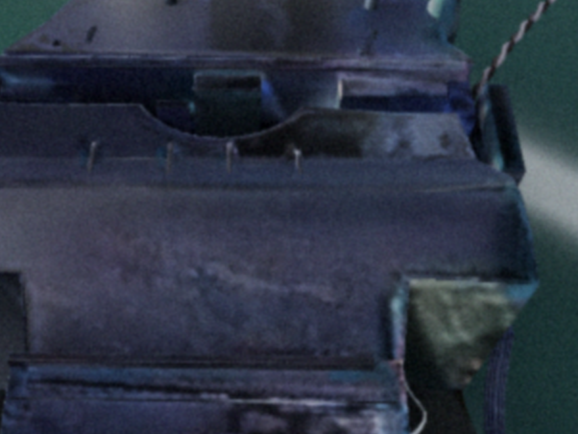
Operator: Checking: how far is point (492,361) from my camera right now?
Robot: Approximately 21.4 centimeters.
Operator: Is point (16,181) more distant from the camera than 6.6 centimeters? Write 1 for yes and 0 for no.
Robot: 1
Operator: At what distance from the camera does the black projector housing at pixel (235,225) appear?
Robot: Approximately 16.7 centimeters.
Operator: Given point (338,221) and point (515,93), return the one closer to the camera.
Robot: Point (338,221).
Operator: Work out how far point (244,45) is from the camera's viewpoint.
Robot: Approximately 20.3 centimeters.
Operator: Say how far point (33,340) is from the black projector housing at pixel (235,225).
Robot: Approximately 4.9 centimeters.
Operator: What's the depth of point (406,177) in this frame?
Robot: Approximately 17.4 centimeters.
Operator: Is point (33,340) at less than 22 centimeters from the camera? Write 1 for yes and 0 for no.
Robot: 1
